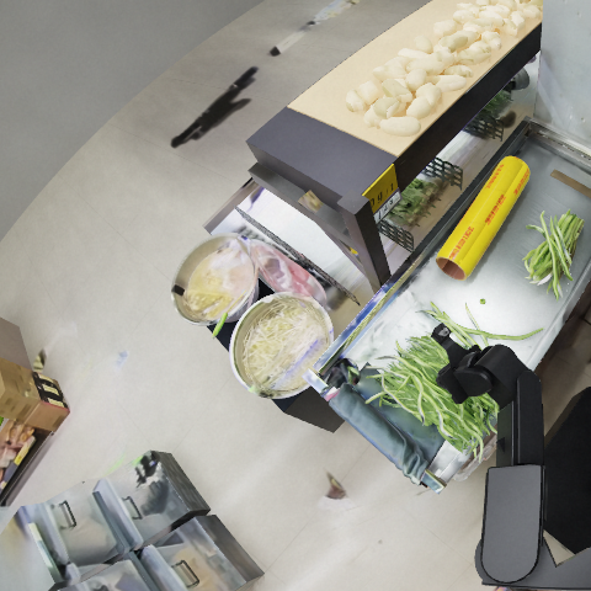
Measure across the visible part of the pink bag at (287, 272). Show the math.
Physical span ≈ 11.1 cm
Endpoints: (275, 290), (295, 263)
Span in the image = √((295 - 275)² + (290 - 263)²) = 34 px
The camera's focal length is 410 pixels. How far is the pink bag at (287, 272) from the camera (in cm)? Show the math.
Depth = focal length · physical span / span in the image = 410 · 11.1 / 34 = 133.9 cm
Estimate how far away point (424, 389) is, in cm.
81.6
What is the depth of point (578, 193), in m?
0.952
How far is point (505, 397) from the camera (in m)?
0.586
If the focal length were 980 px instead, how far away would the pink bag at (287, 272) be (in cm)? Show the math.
Depth = focal length · physical span / span in the image = 980 · 11.1 / 34 = 319.9 cm
